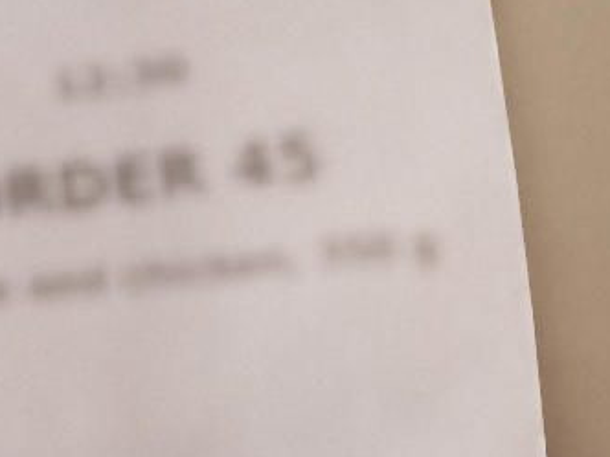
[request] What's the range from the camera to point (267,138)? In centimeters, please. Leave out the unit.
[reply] 10.6
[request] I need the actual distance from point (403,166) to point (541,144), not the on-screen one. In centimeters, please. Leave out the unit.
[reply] 1.1
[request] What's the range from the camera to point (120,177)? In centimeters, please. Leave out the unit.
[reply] 10.5
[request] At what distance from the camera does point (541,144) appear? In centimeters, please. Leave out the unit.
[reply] 10.8
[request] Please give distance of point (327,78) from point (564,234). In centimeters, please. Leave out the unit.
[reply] 2.2
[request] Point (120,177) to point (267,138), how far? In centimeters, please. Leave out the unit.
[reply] 1.2
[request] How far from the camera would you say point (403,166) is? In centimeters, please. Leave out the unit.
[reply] 10.6
